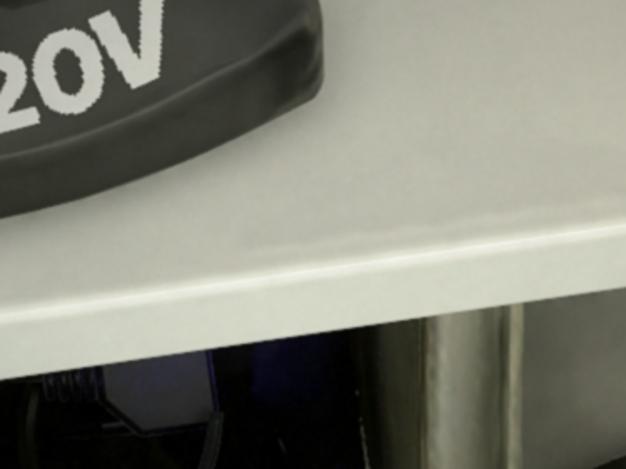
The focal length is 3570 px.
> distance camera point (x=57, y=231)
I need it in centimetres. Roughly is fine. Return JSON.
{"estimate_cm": 55}
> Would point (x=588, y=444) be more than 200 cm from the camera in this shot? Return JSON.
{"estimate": false}
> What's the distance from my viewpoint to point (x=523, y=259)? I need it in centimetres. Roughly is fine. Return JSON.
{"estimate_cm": 55}
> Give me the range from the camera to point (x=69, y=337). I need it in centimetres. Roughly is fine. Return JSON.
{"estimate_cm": 55}
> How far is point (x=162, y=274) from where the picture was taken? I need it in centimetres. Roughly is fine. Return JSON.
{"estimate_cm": 54}
